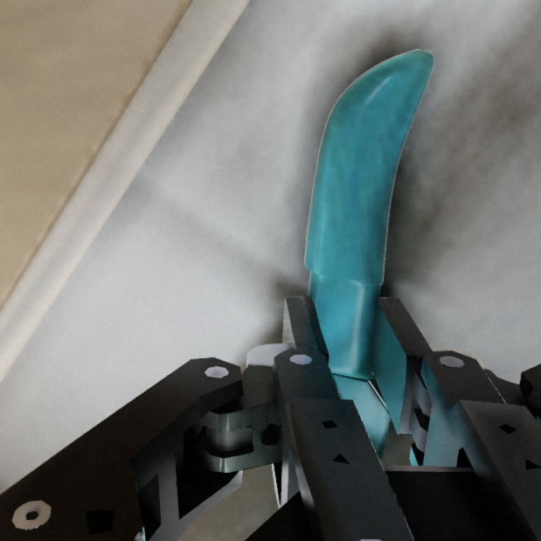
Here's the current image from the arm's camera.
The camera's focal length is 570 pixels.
Depth reading at pixel <257, 440>? Answer: 12.0 cm
Would you say the teal knife seen at <371, 169> or pixel <294, 503> is farther from the camera? Answer: The teal knife seen at <371, 169>
How do pixel <149, 158> and pixel <34, 454> compare, which is closer to the camera? Answer: Pixel <149, 158>
Distance of pixel <164, 362> from the lens? Answer: 18.8 cm
Pixel <135, 34> — depth? Answer: 6.1 cm
Please compute the straight-line distance between pixel <34, 454> and the teal knife seen at <371, 169>. Answer: 15.1 cm
